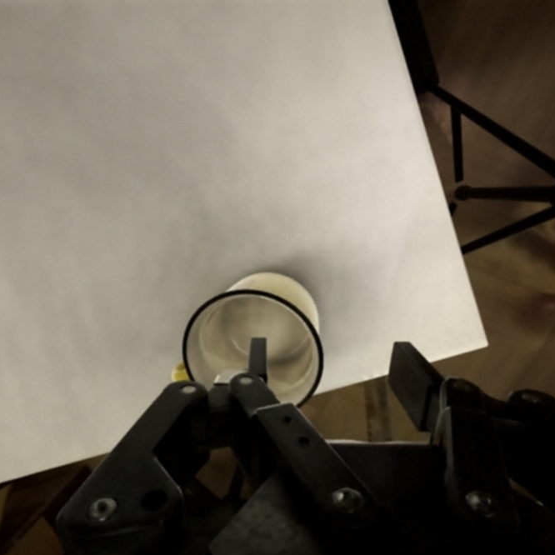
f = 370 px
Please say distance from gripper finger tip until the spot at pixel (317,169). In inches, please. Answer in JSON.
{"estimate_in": 6.8}

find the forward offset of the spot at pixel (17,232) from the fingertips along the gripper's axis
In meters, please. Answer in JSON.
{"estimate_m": 0.194}

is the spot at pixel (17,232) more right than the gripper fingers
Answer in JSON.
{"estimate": false}

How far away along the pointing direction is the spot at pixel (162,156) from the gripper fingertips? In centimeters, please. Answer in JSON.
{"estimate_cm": 17.1}

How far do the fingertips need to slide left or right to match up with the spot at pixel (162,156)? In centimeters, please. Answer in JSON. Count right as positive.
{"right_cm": -11.4}

